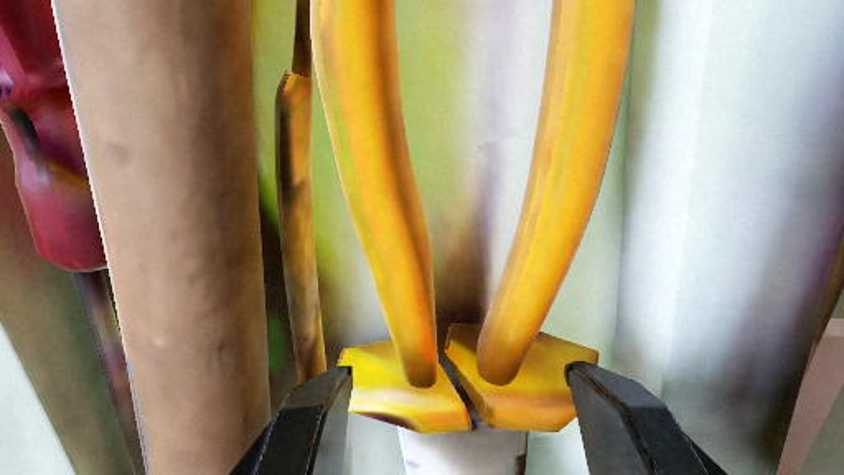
Report fingertip-to-pencil near x=297, y=197 range. [inches] Answer in a sentence.
Measured from the fingertips, the pencil near x=297, y=197 is 2.0 inches away.

To point directly at the point at x=436, y=170, which way does the arm need to shift in the wrist camera view, upward or downward? Answer in a sentence.
In the wrist camera image, pointing straight at the point at x=436, y=170 requires the gripper to move up.

Should the gripper go up or down in the onboard camera view so it's aimed squarely at the point at x=635, y=243? Answer in a sentence.
Per the wrist feed, pointing the jaws at the point at x=635, y=243 needs a move up.

